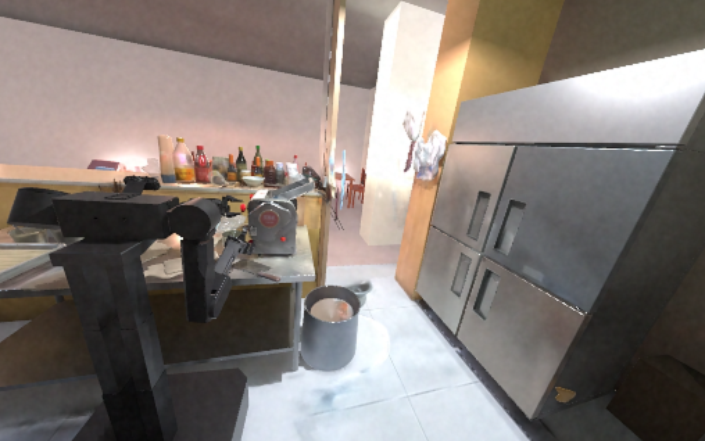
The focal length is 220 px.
Question: If you stretched a string from pixel (7, 362) straight to the pale dough strips at (4, 257), how long would it be, in cm? A rough figure will do. Tell me briefly.
Answer: Roughly 64 cm.

Question: What depth does the camera see pixel (537, 336) at, in cm? A rough figure will do. Tell me briefly.
Answer: 120 cm.

Question: Is the steel fridge door at (444, 257) in front of the pale dough strips at (4, 257), as seen from the camera? Answer yes or no.
Answer: no

Question: How far does the dough sheeter at (274, 235) lie from the point of view of this shot, in cm? A rough figure will do. Answer in a sentence.
Answer: I'd say 130 cm.

Question: Need depth of the grey container at (324, 336) from the camera. (Unit: cm) A rough figure will do. Tell me briefly.
Answer: Around 144 cm.

